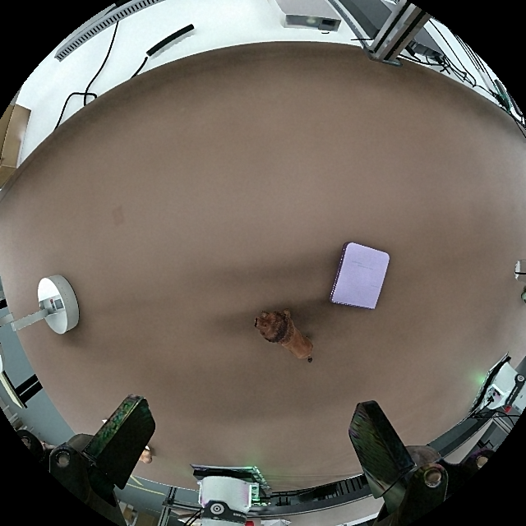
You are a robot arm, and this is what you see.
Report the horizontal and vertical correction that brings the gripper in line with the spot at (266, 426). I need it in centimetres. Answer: Right by 1.1 cm, down by 29.3 cm
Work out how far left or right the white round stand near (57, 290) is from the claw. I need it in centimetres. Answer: Left by 37.6 cm
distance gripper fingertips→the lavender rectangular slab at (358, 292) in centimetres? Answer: About 23.8 cm
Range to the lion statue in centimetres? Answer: About 21.8 cm
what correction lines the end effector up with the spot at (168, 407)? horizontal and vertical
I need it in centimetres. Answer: Left by 18.9 cm, down by 25.6 cm
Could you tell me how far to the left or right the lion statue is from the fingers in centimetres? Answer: Right by 2.9 cm
